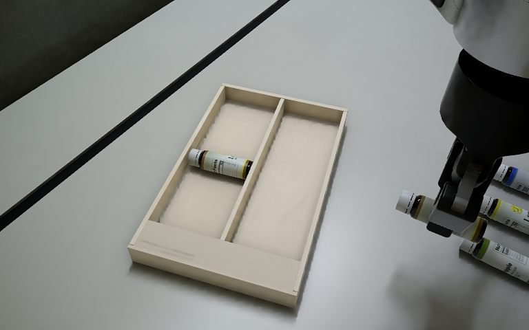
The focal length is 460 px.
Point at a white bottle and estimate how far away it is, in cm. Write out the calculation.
Position in the image: (485, 252)
Edges: (499, 269), (509, 248)
Apparent size = sqrt((509 - 499)^2 + (269 - 248)^2) = 23 px
Physical size: about 2.4 cm
Depth = focal length * physical size / apparent size = 460 * 2.4 / 23 = 48.0 cm
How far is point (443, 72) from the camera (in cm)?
71.9
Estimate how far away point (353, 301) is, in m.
0.464
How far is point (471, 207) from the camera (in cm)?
32.2
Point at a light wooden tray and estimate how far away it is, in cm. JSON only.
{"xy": [296, 144], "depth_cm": 60.3}
